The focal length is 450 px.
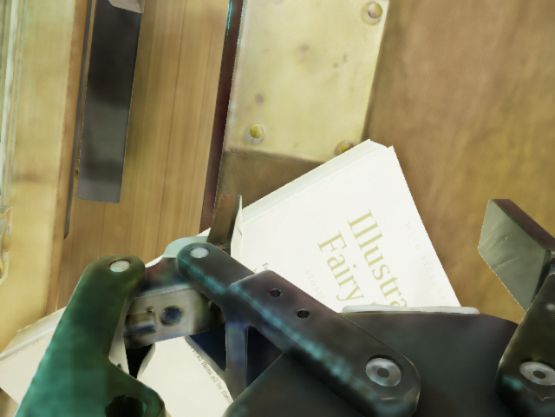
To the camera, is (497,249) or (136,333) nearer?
(136,333)

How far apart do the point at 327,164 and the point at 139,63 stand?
786 millimetres

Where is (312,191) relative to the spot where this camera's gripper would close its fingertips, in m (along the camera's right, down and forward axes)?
(-0.015, -0.007, 0.021)

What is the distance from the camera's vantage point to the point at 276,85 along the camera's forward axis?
213 mm

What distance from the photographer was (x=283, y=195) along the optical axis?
0.694 feet

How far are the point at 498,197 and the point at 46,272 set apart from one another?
0.236 metres

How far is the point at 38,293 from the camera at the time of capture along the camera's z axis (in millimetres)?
230

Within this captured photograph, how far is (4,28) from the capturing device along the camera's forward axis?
0.577ft

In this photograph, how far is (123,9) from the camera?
75.2cm

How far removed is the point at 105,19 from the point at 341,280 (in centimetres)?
71.3

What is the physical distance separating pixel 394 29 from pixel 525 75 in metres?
0.072

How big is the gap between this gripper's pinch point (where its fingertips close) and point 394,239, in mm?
46

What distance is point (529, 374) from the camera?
0.074 m

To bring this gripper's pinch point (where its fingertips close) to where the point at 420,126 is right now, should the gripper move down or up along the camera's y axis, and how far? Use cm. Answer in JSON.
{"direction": "up", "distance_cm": 4.1}

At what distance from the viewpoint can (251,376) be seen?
101 mm

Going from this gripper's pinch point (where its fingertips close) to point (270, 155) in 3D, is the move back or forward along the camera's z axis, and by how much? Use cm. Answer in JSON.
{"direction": "forward", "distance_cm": 4.7}

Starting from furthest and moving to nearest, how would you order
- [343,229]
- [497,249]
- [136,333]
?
[343,229] > [497,249] > [136,333]

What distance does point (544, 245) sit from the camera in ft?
0.412

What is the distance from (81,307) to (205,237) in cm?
4.6

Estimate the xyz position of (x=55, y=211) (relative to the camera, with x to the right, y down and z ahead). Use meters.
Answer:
(-0.110, 0.002, 0.224)

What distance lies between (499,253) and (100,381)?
12.5 centimetres

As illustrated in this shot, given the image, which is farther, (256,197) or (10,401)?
(10,401)

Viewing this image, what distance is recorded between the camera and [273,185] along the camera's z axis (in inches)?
8.77

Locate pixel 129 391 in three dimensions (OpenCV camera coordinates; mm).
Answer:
(-24, 30, 74)

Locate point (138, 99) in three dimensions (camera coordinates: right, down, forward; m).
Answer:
(-0.281, -0.220, 0.910)

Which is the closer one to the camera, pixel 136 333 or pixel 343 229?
pixel 136 333

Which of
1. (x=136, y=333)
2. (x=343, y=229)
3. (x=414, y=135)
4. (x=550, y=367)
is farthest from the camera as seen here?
(x=414, y=135)
